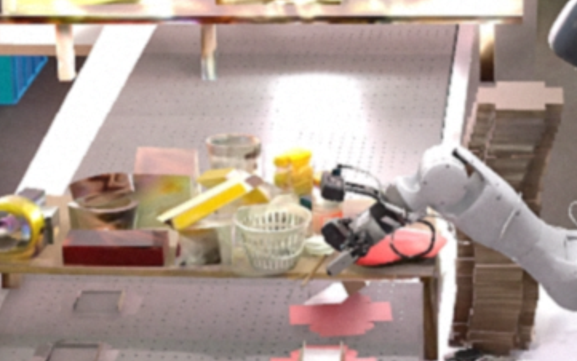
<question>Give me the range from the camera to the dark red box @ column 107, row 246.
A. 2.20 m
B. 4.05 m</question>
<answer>B. 4.05 m</answer>
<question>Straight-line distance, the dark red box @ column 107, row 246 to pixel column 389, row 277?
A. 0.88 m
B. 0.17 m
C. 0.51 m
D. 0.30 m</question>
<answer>C. 0.51 m</answer>
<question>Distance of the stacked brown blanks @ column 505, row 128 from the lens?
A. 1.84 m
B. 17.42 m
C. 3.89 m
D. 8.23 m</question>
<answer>C. 3.89 m</answer>
